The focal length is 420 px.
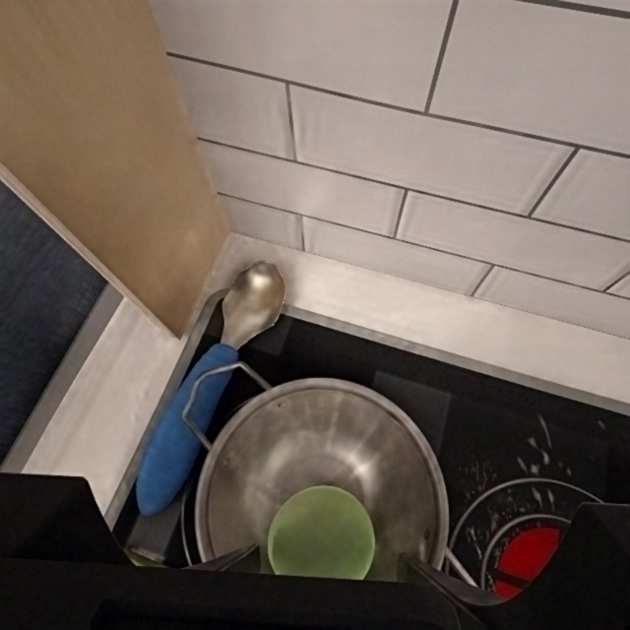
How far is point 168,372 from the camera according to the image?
8.75 inches

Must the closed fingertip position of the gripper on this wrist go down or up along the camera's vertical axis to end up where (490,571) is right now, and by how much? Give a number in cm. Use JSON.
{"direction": "down", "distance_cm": 2.6}

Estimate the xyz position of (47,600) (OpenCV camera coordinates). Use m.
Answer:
(-0.021, 0.023, 0.034)

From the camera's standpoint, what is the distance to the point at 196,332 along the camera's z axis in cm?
22.6

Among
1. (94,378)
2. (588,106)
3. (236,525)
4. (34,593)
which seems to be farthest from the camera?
(94,378)

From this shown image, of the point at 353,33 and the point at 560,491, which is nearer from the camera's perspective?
the point at 353,33

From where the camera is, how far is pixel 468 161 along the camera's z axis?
0.499ft

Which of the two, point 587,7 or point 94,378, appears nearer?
point 587,7

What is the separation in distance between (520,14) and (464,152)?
4.7cm

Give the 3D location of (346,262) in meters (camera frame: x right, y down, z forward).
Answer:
(0.019, -0.031, 0.244)

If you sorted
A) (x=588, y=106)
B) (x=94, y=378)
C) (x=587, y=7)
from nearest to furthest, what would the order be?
(x=587, y=7)
(x=588, y=106)
(x=94, y=378)

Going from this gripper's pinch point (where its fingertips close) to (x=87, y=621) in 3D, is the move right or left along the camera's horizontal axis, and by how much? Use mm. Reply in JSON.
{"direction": "left", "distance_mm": 22}

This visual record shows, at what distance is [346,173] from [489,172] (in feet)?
0.186

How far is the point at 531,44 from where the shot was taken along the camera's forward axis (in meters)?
0.111

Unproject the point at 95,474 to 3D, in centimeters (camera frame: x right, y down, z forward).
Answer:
(-10.6, 7.7, 20.3)

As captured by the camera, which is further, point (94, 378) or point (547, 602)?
point (94, 378)

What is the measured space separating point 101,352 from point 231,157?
126 millimetres

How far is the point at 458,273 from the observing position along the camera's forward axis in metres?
0.218

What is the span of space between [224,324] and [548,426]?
0.169m

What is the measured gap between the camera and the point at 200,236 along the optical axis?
0.714 ft

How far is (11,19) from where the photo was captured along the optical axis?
9.8 cm

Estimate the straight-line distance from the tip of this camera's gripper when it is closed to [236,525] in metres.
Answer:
0.051

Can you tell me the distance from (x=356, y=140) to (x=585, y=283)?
12.4cm

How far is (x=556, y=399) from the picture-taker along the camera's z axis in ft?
0.678

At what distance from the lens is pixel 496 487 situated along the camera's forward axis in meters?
0.192

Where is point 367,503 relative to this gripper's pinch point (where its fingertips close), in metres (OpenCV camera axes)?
(0.019, 0.002, 0.046)

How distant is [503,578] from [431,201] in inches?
6.40
